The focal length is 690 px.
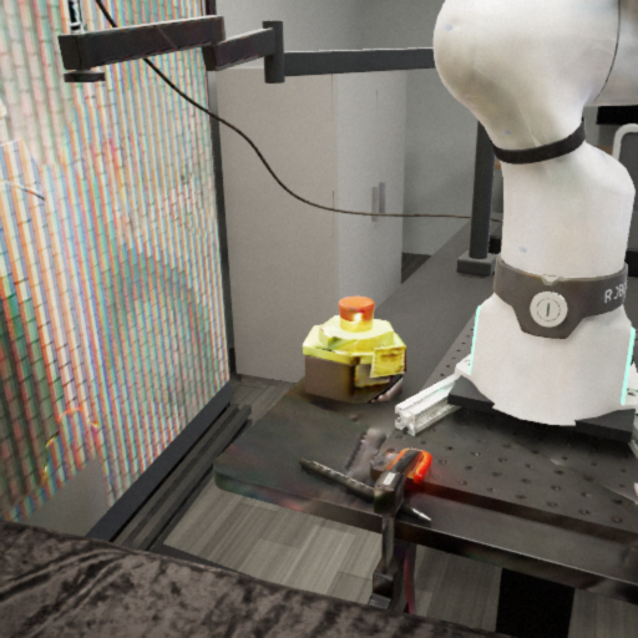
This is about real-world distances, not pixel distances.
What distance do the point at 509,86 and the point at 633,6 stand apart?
0.105 meters

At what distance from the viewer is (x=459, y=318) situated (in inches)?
39.85

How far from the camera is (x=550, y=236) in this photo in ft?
1.942

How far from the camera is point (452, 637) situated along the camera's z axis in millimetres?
492

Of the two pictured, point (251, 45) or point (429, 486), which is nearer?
point (429, 486)

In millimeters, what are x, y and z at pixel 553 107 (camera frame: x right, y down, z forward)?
(185, -167, 542)

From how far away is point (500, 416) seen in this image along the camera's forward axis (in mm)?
716

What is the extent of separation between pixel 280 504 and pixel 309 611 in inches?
4.99

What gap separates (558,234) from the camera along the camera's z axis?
1.930ft

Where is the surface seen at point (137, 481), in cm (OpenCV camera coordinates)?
(-50.6, 45.4, 191.4)

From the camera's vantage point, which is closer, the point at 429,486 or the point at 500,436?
the point at 429,486

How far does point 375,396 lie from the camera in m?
0.768

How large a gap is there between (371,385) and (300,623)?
1.000ft

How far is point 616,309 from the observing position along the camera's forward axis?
62.9cm

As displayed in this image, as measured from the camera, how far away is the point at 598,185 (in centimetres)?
56.8

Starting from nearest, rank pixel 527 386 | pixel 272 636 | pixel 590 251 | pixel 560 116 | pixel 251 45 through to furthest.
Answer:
pixel 272 636 → pixel 560 116 → pixel 590 251 → pixel 527 386 → pixel 251 45

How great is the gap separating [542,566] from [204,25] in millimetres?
594
